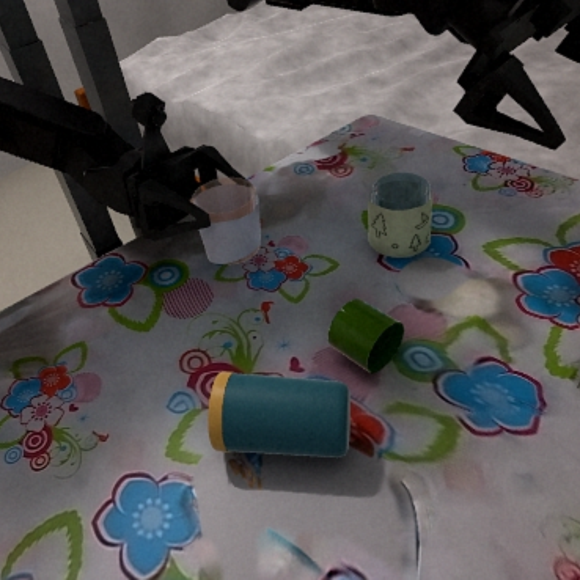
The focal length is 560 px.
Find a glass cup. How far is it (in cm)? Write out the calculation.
Pixel: (392, 222)
Edge pixels: (400, 173), (400, 257)
Span in the image = 257 - 173 = 84 px
Actual span ~ 9.2 cm
Distance = focal length * actual span / span in the image = 560 * 9.2 / 84 = 61.3 cm
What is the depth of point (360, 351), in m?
0.477
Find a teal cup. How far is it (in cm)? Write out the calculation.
Pixel: (274, 422)
Edge pixels: (209, 411), (350, 418)
Span in the image = sqrt((350 - 209)**2 + (418 - 411)**2) = 141 px
Actual span ~ 10.7 cm
Distance = focal length * actual span / span in the image = 560 * 10.7 / 141 = 42.5 cm
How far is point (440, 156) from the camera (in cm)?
74.1
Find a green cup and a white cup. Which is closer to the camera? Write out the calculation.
Green cup: pixel (373, 351), depth ~ 51.8 cm
White cup: pixel (241, 236), depth ~ 58.9 cm
Depths: 51.8 < 58.9
Closer: green cup
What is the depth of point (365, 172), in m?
0.741
